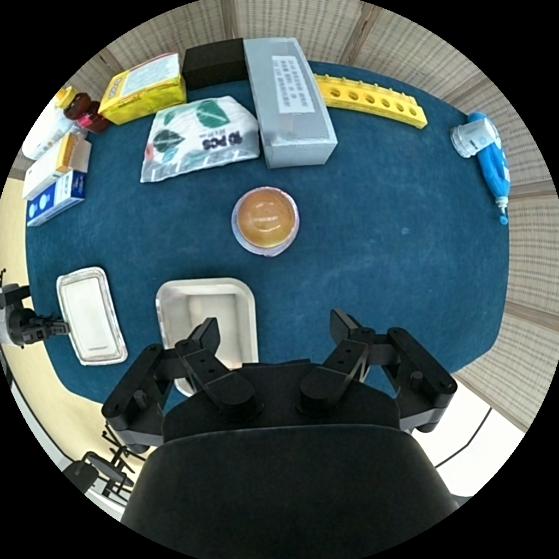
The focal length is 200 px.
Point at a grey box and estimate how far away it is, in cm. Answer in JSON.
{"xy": [283, 124], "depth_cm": 17.9}
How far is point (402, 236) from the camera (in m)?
0.272
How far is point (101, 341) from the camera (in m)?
0.246
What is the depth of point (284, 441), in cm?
2.2
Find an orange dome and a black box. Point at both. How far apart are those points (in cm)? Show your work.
Orange dome: at (277, 219), depth ≈ 20.3 cm
Black box: at (200, 69), depth ≈ 16.3 cm
Gap across the image ≈ 28.0 cm
Depth gap = 20.3 - 16.3 = 4.0 cm
Distance = √(gap across the image² + depth gap²) = √(28.0² + 4.0²) = 28.3 cm
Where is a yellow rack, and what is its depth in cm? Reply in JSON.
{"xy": [380, 97], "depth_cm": 20.9}
